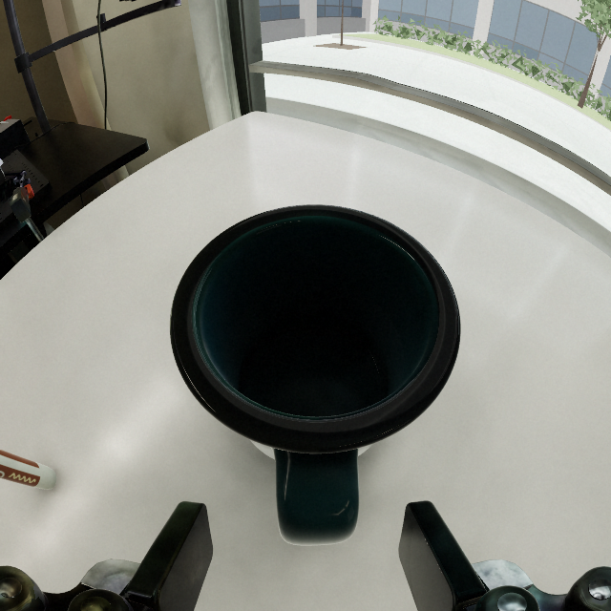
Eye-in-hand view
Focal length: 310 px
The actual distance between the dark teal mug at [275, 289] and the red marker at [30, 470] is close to 189 mm.
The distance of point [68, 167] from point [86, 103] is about 1119 mm.
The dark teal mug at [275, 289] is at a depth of 163 mm.
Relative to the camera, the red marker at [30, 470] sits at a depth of 117 mm.
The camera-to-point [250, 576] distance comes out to 119 mm.
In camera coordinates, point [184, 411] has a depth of 174 mm.
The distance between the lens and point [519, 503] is 132 mm.
